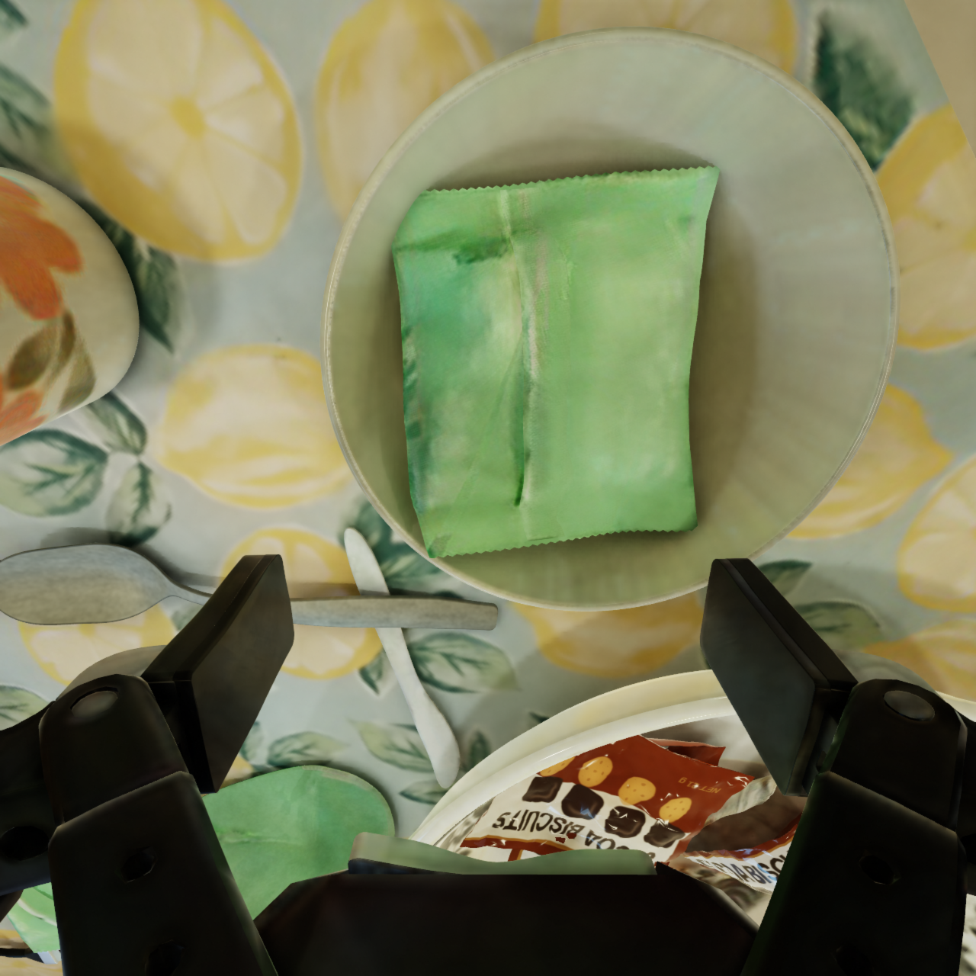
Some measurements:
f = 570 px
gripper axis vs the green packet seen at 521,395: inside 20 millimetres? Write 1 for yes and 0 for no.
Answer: 0
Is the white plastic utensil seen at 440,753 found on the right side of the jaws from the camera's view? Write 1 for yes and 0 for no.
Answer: 0
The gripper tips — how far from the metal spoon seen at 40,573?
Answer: 212 millimetres
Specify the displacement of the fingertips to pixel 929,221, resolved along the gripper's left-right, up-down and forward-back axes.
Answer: Right by 143 millimetres, then up by 76 millimetres, then forward by 94 millimetres
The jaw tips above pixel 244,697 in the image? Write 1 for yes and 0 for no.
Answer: 1
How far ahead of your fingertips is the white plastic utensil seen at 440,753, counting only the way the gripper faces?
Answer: 104 millimetres
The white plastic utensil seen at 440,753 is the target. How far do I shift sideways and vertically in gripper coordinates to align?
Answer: Left by 25 millimetres, then down by 165 millimetres
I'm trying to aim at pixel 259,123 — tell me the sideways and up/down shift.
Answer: Left by 73 millimetres, then up by 104 millimetres
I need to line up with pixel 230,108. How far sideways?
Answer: Left by 81 millimetres
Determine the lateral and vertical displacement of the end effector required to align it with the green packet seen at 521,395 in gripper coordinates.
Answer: Right by 8 millimetres, then up by 31 millimetres
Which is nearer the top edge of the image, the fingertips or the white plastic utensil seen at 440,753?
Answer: The fingertips
